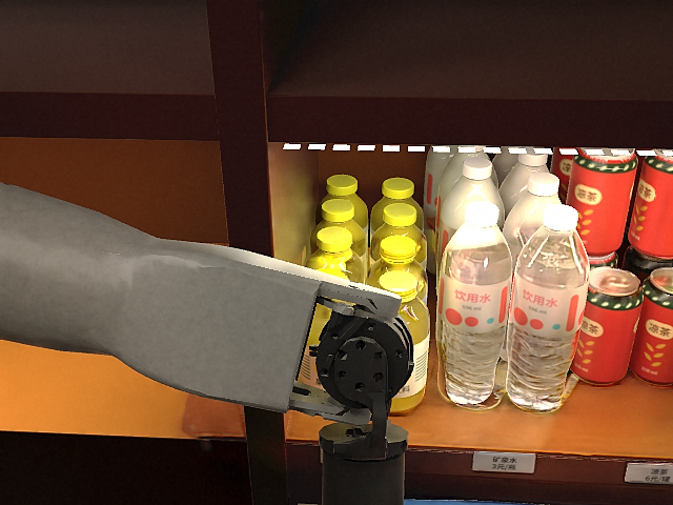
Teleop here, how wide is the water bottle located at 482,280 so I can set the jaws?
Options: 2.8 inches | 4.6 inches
2.8 inches
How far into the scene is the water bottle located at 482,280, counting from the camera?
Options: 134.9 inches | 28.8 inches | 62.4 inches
28.8 inches
